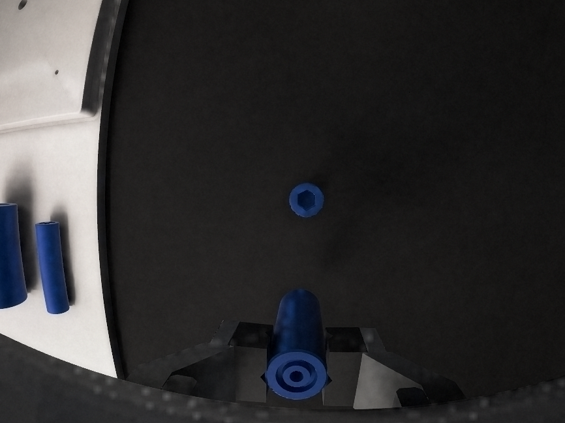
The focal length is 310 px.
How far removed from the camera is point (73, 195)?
14.0 centimetres

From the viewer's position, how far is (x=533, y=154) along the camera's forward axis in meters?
0.128

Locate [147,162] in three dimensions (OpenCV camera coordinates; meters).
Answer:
(-0.067, -0.024, 0.143)

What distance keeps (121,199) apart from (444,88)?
170mm

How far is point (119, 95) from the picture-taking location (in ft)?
0.462

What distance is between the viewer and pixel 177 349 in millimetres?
151

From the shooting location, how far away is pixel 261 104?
0.137 m

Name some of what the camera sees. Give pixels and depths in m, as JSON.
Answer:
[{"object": "thin blue rod", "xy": [52, 294], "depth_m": 0.132}, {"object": "small blue fastener", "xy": [312, 199], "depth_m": 0.116}]

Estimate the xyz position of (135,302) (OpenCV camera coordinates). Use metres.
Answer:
(-0.079, 0.049, 0.151)

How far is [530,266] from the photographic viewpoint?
134mm

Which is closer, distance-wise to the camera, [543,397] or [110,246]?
[543,397]

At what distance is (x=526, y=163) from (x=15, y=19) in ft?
1.029

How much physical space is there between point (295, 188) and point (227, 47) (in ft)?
0.265

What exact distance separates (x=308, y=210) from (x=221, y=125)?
6.1cm

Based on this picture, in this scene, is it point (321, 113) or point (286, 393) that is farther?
point (321, 113)

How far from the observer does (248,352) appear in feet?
0.233

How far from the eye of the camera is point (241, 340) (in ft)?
0.243

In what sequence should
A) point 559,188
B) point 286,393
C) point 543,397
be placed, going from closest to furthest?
point 543,397, point 286,393, point 559,188
